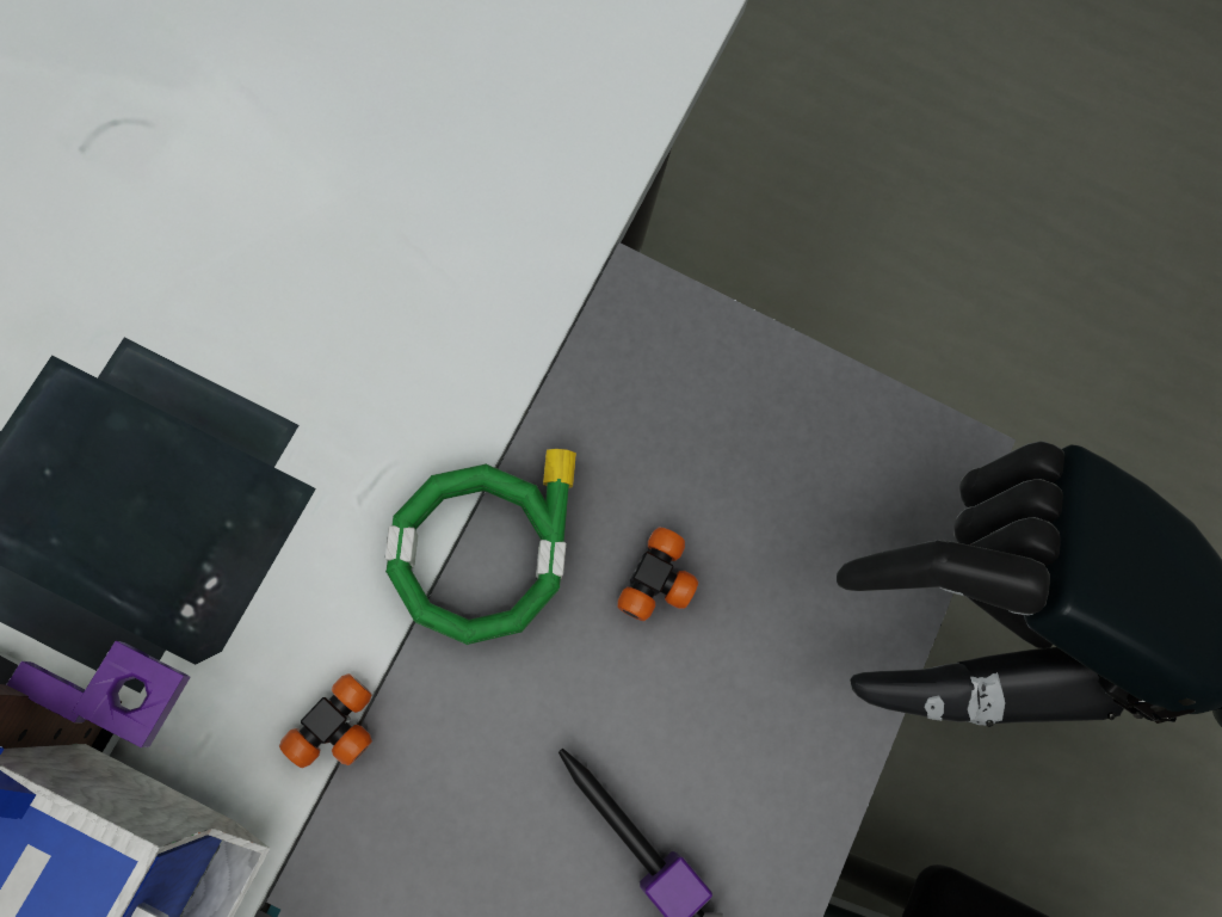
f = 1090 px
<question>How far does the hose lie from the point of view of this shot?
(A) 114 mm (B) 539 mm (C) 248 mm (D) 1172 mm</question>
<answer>B</answer>
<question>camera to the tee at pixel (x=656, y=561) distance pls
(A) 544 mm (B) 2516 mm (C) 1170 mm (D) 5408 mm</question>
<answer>A</answer>
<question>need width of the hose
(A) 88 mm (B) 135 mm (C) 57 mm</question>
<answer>A</answer>
